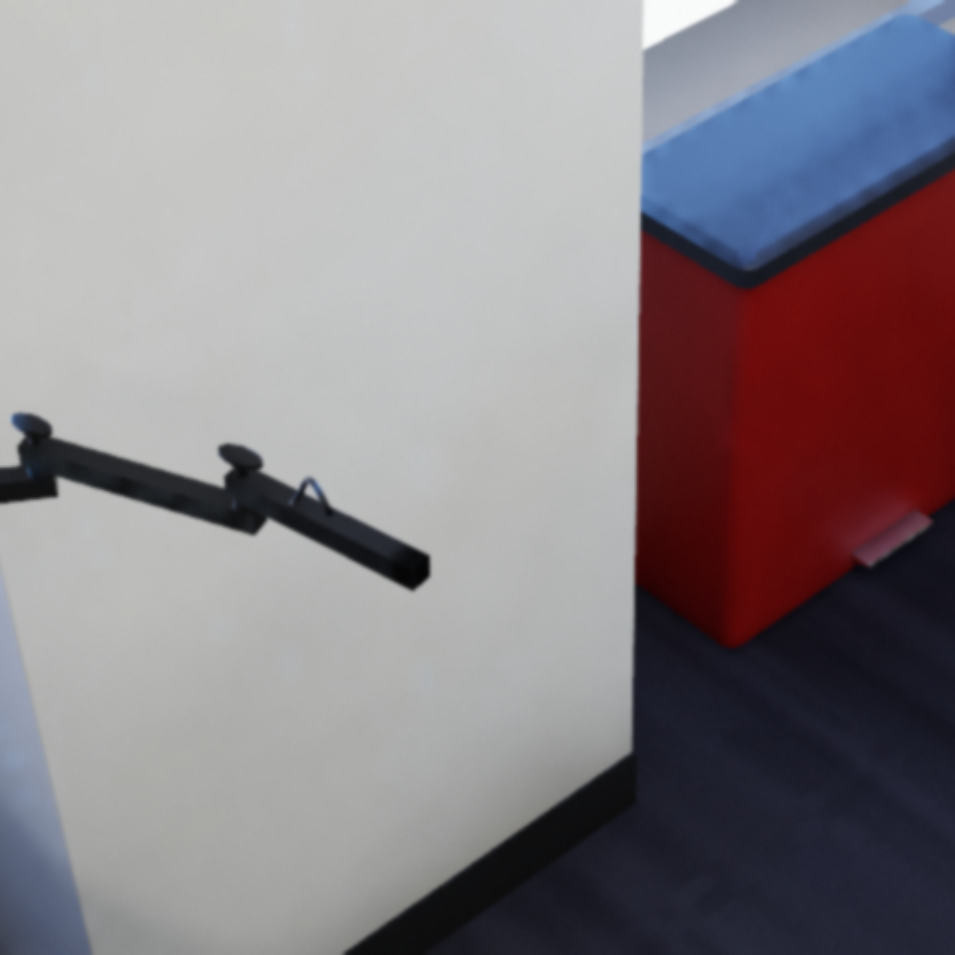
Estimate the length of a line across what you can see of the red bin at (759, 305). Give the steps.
Actual span ≈ 76.2 cm
Edge pixels: (840, 576), (850, 41)
Apparent span = √((850 − 840)² + (576 − 41)²) = 535 px
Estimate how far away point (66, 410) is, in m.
2.237
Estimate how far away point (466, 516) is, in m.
2.725
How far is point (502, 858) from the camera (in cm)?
312.7
